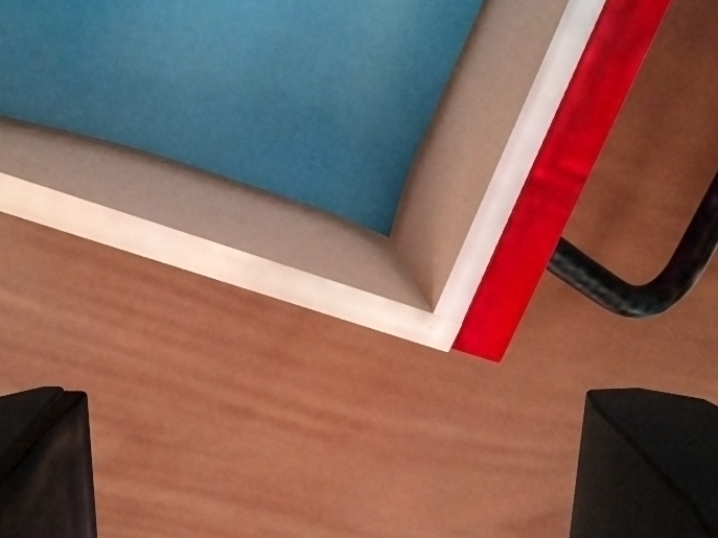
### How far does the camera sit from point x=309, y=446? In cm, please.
22.3 cm

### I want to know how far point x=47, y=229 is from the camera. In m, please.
0.194 m

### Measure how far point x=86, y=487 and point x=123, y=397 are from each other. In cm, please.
13.9 cm

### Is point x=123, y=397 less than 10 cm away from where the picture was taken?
no

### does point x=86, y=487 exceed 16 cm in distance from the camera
no

